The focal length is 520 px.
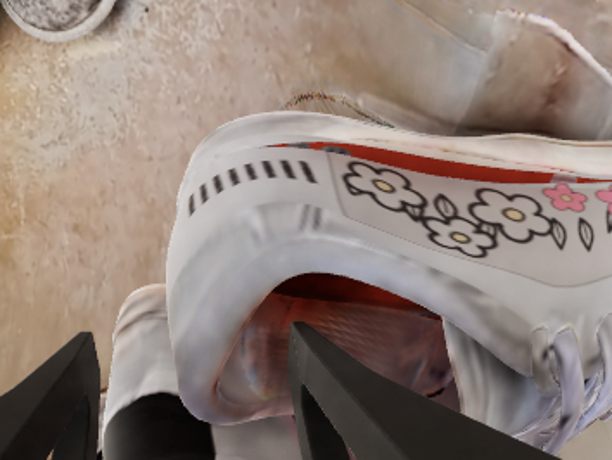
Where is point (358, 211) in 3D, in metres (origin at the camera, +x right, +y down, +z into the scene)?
(0.011, -0.004, 0.106)

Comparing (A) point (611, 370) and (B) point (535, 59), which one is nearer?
(A) point (611, 370)

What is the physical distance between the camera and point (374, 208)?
0.352 ft

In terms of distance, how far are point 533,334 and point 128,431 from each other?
0.370 feet

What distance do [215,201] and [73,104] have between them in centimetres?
22.7

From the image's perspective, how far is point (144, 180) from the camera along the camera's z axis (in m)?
0.275

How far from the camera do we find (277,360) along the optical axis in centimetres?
13.9

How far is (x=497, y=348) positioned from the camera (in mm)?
96

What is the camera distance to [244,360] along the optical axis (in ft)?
0.436

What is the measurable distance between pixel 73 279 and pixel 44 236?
3.8 centimetres

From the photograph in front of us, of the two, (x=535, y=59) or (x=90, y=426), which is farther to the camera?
(x=535, y=59)

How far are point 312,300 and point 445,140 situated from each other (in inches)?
2.55

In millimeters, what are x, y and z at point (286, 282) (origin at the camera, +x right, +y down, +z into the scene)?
(-6, 16, 159)

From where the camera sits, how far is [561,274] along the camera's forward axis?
101 mm

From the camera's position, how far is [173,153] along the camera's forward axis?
268mm

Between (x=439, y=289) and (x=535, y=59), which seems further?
(x=535, y=59)

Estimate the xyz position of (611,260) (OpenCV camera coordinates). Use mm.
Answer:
(72, 7, 106)

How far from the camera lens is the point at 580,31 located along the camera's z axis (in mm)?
121

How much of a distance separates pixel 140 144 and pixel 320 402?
22.7 centimetres

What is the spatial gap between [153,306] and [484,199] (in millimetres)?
109

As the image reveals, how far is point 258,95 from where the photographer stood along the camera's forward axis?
0.227 m
